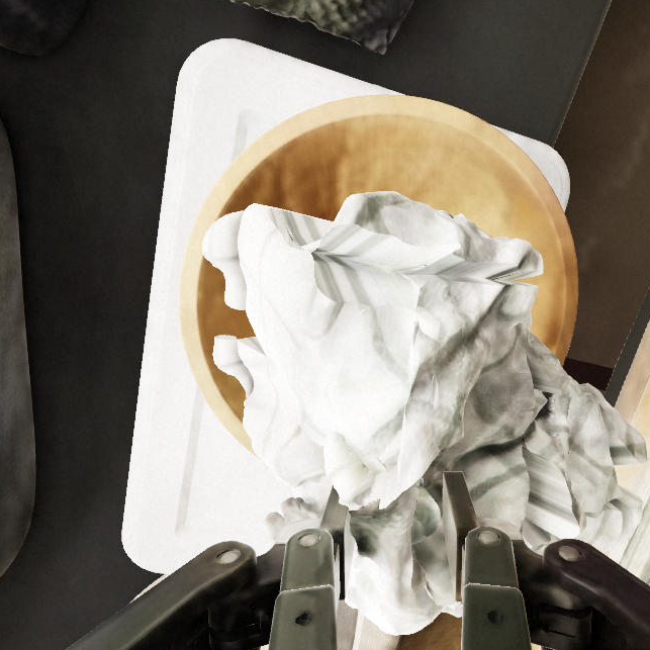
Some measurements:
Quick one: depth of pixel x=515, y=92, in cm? 53.3 cm
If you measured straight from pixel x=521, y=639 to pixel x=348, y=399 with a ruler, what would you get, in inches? 3.1 in
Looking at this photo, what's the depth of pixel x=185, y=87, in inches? 16.0 in
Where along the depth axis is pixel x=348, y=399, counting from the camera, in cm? 13.4 cm
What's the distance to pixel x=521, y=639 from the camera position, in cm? 6.5 cm
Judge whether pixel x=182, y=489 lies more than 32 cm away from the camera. yes
